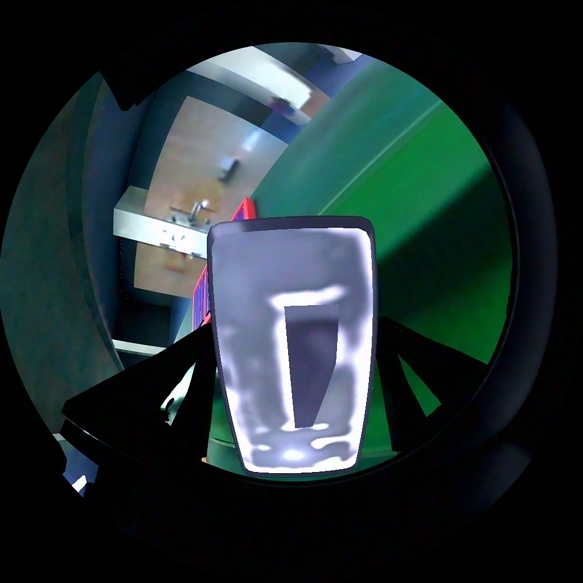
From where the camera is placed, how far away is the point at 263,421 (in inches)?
3.95

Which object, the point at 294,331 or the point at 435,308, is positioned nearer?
the point at 294,331

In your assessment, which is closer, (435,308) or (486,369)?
(486,369)

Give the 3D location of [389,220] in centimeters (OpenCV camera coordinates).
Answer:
(13.6, -9.9, 24.8)

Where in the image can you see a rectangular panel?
(313,269)

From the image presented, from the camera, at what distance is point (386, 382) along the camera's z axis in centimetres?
8.2

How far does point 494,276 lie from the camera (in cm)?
13.2

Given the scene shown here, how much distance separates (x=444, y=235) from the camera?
183 millimetres

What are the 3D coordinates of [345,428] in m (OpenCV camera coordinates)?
(0.033, 0.084, 0.100)

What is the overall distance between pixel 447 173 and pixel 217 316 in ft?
1.00

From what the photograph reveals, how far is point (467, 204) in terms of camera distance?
0.519 feet

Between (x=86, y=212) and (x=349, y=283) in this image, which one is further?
(x=86, y=212)

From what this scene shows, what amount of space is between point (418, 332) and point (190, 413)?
0.739 feet

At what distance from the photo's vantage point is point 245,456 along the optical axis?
103mm

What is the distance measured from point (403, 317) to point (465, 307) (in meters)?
0.08

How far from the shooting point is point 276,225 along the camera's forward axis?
0.306ft

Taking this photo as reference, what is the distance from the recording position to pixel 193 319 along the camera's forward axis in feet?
2.92

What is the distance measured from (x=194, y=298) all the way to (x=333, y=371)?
3.270 ft
